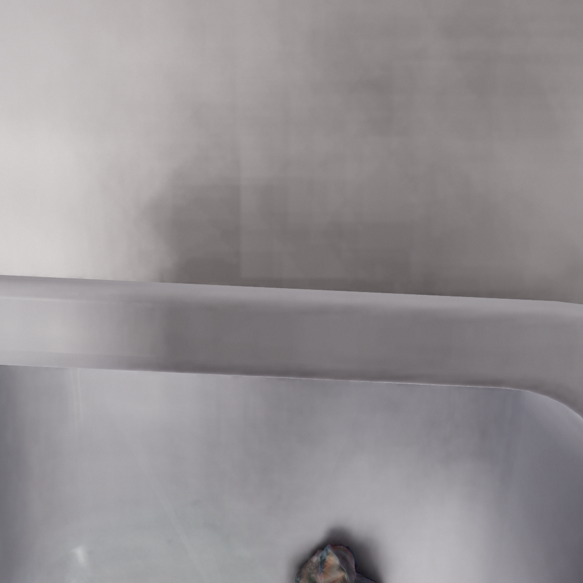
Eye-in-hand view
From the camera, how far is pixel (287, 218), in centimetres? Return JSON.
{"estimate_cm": 10.7}
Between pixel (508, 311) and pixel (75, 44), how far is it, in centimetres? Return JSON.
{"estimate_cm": 8.2}
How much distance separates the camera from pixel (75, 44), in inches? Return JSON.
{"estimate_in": 3.9}
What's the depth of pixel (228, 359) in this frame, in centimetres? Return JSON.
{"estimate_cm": 11.1}
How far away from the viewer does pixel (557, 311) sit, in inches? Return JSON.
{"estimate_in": 4.2}
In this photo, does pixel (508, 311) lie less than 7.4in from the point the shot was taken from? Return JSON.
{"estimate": true}
